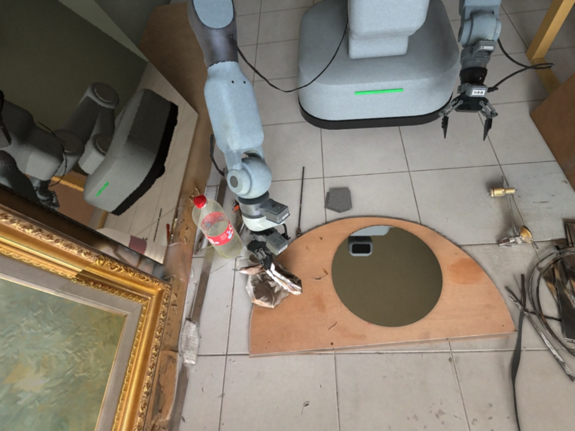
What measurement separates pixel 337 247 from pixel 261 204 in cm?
39.5

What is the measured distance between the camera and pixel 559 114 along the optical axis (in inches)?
45.39

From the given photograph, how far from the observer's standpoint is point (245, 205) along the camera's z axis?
2.550 feet

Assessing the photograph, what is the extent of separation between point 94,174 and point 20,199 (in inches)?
7.09

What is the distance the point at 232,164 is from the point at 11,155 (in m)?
0.459

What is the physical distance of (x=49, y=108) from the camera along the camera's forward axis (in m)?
0.798

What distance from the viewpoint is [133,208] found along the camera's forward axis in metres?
0.959

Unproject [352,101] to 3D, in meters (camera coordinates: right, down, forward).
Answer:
(0.230, -0.400, 1.179)

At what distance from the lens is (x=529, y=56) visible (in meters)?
1.417

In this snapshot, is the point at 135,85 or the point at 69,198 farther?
the point at 135,85

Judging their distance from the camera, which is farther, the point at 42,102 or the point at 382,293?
the point at 382,293

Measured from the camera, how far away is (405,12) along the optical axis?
34.90 inches

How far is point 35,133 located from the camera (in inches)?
29.75

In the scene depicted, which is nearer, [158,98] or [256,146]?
[256,146]

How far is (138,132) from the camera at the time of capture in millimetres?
1038

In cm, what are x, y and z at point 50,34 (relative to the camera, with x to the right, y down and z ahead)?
(-59.4, -45.4, 84.1)

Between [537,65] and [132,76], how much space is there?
114.6 cm
